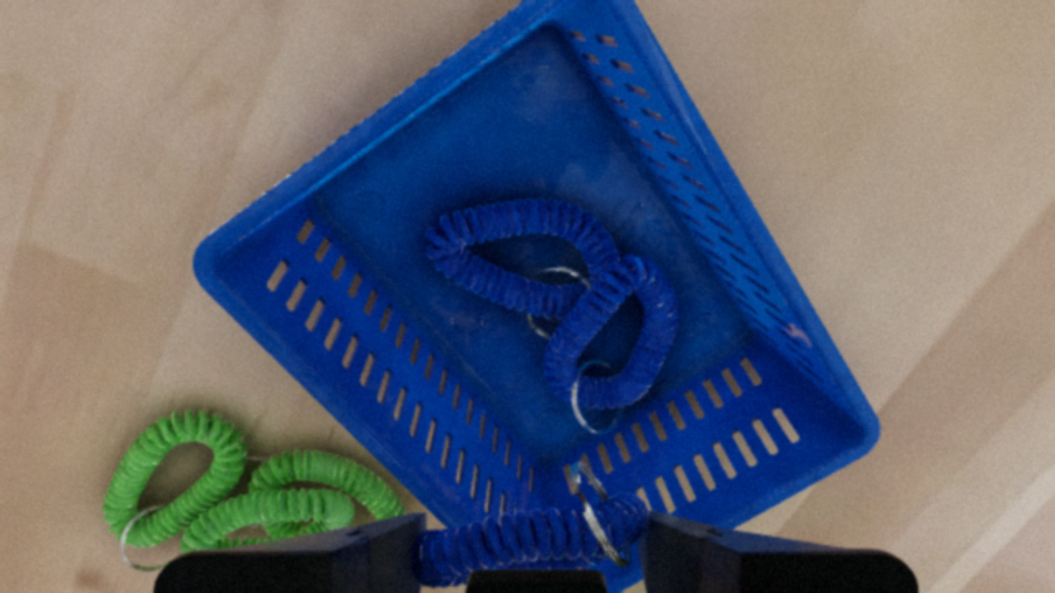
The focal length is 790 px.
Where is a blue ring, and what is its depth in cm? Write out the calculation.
Pixel: (577, 550)
Edges: (418, 536), (647, 508)
Size in pixels = sqrt((647 - 418)**2 + (536 - 508)**2) = 231 px
True size ~ 5.2 cm
Distance = focal length * true size / size in pixels = 790 * 5.2 / 231 = 17.8 cm
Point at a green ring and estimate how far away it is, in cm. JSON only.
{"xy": [135, 457], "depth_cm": 25.7}
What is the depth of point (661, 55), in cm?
16.7
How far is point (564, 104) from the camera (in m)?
0.226
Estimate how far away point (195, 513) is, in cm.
26.9
